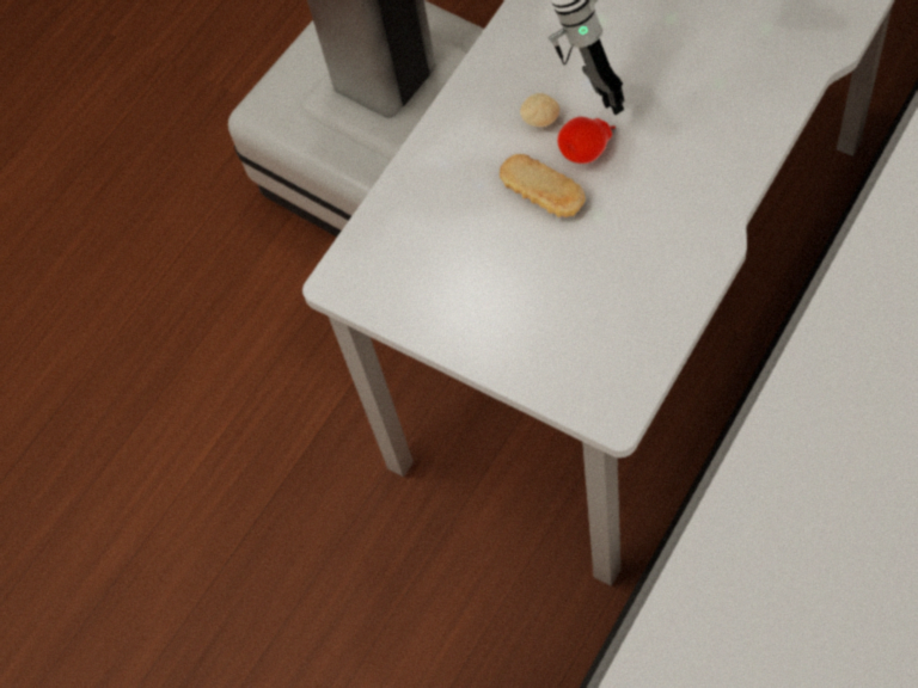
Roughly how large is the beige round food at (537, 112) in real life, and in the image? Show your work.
Physical size ≈ 5.9 cm
Endpoints: (527, 123), (552, 97)
Size in the image = sqrt((552 - 527)^2 + (123 - 97)^2) = 36 px
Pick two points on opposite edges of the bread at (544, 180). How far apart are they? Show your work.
Physical size ≈ 6.6 cm
Endpoints: (532, 202), (551, 168)
Size in the image = sqrt((551 - 532)^2 + (202 - 168)^2) = 39 px
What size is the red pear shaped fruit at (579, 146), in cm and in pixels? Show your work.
Physical size ≈ 8.1 cm
Endpoints: (572, 162), (592, 118)
Size in the image = sqrt((592 - 572)^2 + (162 - 118)^2) = 48 px
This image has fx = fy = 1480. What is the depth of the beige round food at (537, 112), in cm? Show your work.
Distance = focal length * physical size / size in the image = 1480 * 5.9 / 36 = 242.6 cm
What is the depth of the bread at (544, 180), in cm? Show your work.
Distance = focal length * physical size / size in the image = 1480 * 6.6 / 39 = 250.5 cm
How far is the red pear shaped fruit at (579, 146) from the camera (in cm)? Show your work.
Distance = focal length * physical size / size in the image = 1480 * 8.1 / 48 = 249.8 cm
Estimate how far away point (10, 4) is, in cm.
371.9
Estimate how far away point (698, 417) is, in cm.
300.2
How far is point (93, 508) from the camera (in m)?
3.053
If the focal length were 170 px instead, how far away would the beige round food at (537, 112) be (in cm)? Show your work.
Distance = focal length * physical size / size in the image = 170 * 5.9 / 36 = 27.9 cm
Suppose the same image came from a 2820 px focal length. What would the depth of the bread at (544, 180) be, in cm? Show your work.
Distance = focal length * physical size / size in the image = 2820 * 6.6 / 39 = 477.2 cm
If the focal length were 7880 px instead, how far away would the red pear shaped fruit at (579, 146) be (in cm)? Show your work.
Distance = focal length * physical size / size in the image = 7880 * 8.1 / 48 = 1329.8 cm
